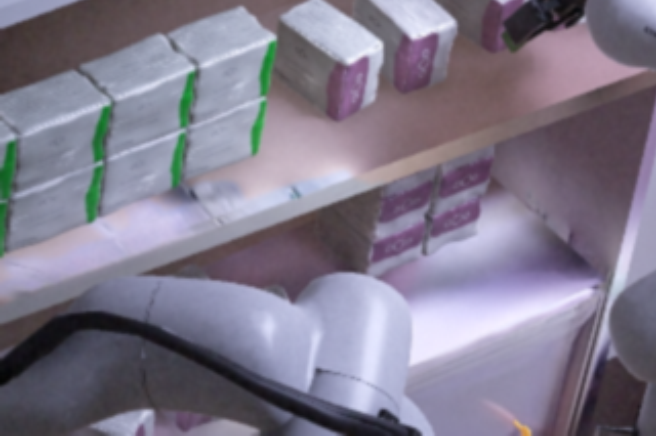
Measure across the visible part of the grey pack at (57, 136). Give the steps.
Physical span ≈ 9.1 cm
Edge pixels: (38, 82), (70, 171)
Span in pixels = √((70 − 38)² + (171 − 82)²) = 95 px
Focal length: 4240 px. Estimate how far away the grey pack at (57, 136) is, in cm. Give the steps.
Depth = focal length × physical span ÷ span in pixels = 4240 × 9.1 ÷ 95 = 406.1 cm
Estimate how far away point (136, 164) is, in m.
4.058
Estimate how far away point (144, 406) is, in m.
3.448
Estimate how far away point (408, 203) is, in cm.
453.8
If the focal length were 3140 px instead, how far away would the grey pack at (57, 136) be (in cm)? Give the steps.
Depth = focal length × physical span ÷ span in pixels = 3140 × 9.1 ÷ 95 = 300.8 cm
